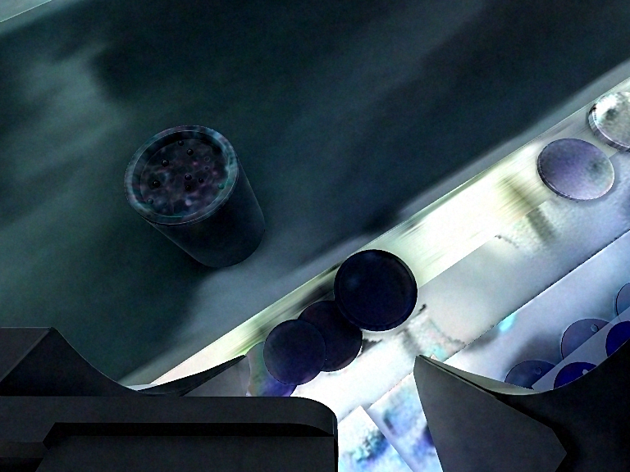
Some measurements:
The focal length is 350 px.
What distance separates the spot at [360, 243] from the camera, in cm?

30.2 cm

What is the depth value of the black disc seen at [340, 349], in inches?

9.7 in

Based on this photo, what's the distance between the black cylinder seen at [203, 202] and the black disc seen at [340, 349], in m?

0.135 m

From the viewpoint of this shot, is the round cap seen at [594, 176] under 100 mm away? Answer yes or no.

no

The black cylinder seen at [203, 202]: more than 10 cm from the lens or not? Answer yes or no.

yes

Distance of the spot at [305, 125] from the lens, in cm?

34.8 cm

